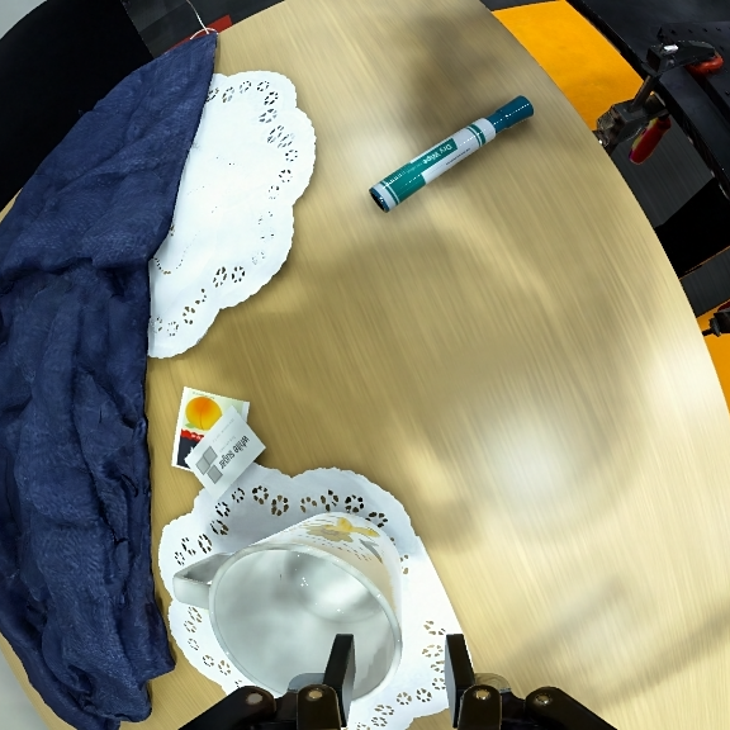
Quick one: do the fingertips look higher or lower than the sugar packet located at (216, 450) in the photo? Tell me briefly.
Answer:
In the photo, the fingertips appear lower than the sugar packet located at (216, 450).
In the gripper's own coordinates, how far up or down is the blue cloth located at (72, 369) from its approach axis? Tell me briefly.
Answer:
I'd say 122 mm up.
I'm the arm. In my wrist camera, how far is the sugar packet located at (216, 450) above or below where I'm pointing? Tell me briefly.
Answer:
Nudge it 69 mm up.
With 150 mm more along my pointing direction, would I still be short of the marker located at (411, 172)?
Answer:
nope
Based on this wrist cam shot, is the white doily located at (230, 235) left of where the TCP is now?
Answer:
yep
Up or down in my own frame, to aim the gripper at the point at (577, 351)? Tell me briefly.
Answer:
It's up in the gripper's frame.
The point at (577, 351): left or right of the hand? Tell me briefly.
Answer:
The point at (577, 351)? right.
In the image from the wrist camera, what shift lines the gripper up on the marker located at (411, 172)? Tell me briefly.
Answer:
Roughly 7 mm right and 244 mm up.
